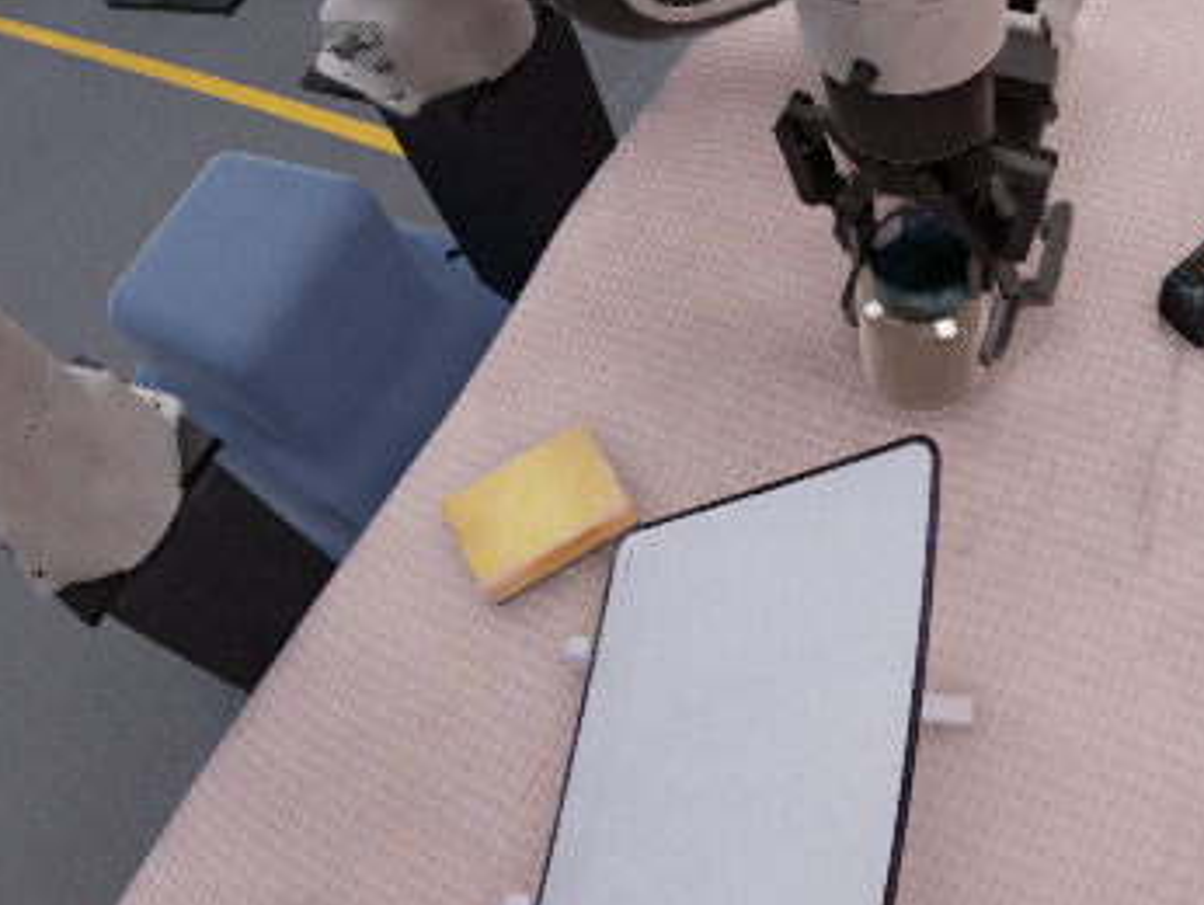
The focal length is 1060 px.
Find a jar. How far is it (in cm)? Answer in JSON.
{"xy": [951, 349], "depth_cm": 53.7}
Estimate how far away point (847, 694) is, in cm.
38.2
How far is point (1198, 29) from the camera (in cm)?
67.4
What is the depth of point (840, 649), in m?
0.40
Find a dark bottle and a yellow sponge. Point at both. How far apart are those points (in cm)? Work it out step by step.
Dark bottle: pixel (1202, 294), depth ≈ 52.6 cm
Yellow sponge: pixel (541, 541), depth ≈ 60.5 cm
Gap across the image ≈ 41.0 cm
Depth gap = 60.5 - 52.6 = 7.9 cm
Straight-line distance = √(gap across the image² + depth gap²) = √(41.0² + 7.9²) = 41.8 cm
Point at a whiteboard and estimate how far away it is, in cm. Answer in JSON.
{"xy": [718, 851], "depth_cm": 40.1}
